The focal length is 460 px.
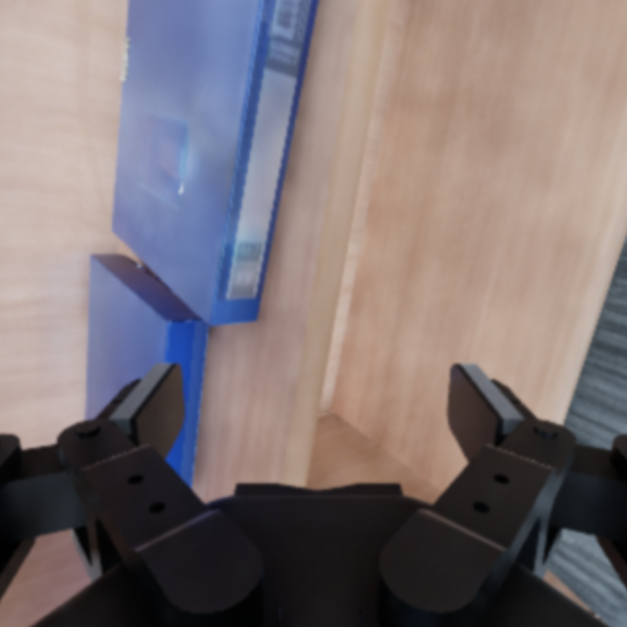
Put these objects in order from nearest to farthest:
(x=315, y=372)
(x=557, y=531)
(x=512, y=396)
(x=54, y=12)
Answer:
(x=557, y=531), (x=512, y=396), (x=315, y=372), (x=54, y=12)

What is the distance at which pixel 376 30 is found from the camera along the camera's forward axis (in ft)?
0.820

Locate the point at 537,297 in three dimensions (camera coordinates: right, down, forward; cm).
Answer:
(29.6, -2.3, 60.0)

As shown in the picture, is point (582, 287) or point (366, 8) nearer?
point (366, 8)

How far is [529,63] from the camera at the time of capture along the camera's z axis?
58.2cm

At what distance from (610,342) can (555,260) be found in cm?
12.6

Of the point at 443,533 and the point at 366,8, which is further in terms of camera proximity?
the point at 366,8

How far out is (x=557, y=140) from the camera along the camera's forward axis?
0.565 meters

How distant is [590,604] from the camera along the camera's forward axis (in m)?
0.629

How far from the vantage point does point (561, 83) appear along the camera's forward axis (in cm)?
55.5

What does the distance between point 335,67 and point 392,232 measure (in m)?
0.541

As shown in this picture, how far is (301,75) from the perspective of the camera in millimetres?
271

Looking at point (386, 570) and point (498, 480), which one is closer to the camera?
point (386, 570)

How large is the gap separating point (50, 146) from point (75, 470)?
51.8 centimetres

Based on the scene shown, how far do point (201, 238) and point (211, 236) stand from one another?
1.4 centimetres

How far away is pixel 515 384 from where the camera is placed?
0.633 metres

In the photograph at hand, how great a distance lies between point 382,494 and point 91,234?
0.558 m

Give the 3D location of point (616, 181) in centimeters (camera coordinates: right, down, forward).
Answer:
(35.0, -15.3, 52.0)

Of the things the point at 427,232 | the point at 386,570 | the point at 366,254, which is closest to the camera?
the point at 386,570

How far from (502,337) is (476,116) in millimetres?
316

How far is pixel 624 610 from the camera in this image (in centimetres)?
59.8

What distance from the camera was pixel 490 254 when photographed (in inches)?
25.43

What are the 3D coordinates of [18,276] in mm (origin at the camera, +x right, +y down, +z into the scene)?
(-332, -44, 519)
